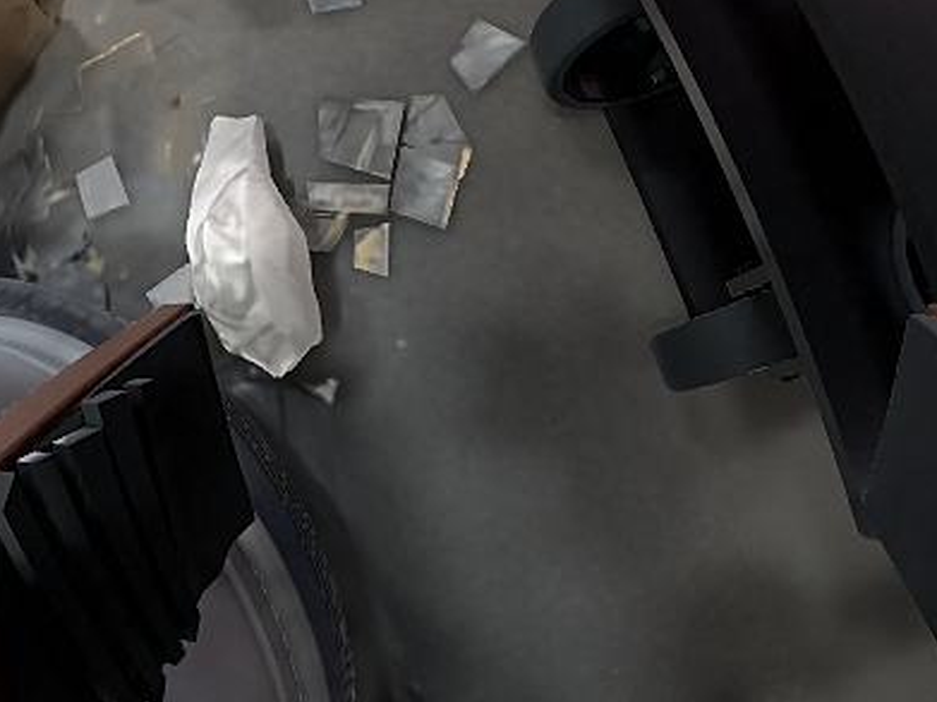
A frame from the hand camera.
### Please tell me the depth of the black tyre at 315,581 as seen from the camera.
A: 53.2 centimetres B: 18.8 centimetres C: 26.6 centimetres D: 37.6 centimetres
D

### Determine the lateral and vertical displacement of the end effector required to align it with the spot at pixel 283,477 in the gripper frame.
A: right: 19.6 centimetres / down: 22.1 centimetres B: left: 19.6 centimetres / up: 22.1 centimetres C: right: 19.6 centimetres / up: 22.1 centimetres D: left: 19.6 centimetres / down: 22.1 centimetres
D

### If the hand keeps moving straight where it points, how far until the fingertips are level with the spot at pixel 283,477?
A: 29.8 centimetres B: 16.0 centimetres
A

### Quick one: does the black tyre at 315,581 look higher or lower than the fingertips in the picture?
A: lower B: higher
A

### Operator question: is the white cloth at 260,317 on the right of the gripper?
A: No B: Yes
A

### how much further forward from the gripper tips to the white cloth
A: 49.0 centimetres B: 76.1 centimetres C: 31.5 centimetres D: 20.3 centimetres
C

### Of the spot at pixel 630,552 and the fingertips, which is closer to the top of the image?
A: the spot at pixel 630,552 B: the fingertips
B

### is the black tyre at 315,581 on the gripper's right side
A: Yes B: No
B

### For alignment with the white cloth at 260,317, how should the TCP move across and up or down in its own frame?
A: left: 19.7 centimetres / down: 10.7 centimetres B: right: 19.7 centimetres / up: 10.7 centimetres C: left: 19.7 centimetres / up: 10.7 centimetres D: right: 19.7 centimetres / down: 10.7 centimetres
A

